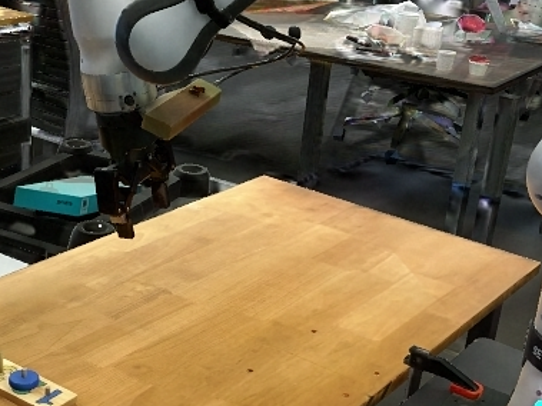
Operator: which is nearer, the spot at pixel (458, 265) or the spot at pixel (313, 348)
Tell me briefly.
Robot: That would be the spot at pixel (313, 348).
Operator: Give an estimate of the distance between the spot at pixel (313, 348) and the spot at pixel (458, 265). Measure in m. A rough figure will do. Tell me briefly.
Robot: ~0.4 m
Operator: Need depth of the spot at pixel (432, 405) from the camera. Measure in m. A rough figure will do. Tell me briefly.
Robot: It's 1.3 m away.
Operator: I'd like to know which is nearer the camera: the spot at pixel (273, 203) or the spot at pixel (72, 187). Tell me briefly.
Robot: It's the spot at pixel (273, 203).
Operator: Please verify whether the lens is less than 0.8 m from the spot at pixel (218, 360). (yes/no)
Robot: no
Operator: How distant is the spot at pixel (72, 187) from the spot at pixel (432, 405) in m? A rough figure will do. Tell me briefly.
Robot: Roughly 1.3 m.
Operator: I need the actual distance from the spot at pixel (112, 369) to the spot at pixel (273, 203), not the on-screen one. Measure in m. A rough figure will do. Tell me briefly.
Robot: Estimated: 0.7 m.
